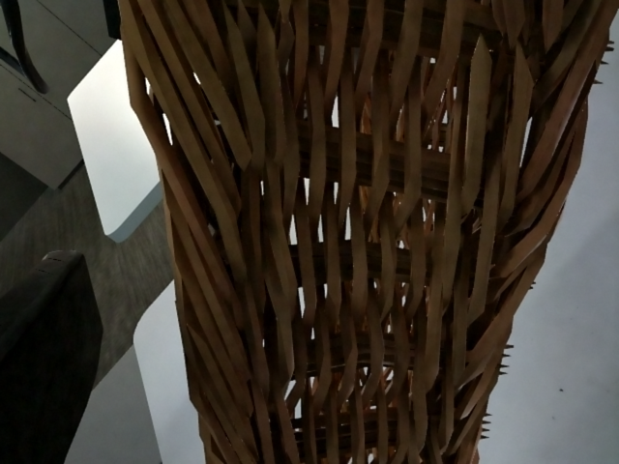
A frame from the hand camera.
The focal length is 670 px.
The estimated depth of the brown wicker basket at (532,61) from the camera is 3.9 inches.
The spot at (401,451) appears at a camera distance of 6.1 inches.
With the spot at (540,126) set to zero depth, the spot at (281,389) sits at 1.0 inches.
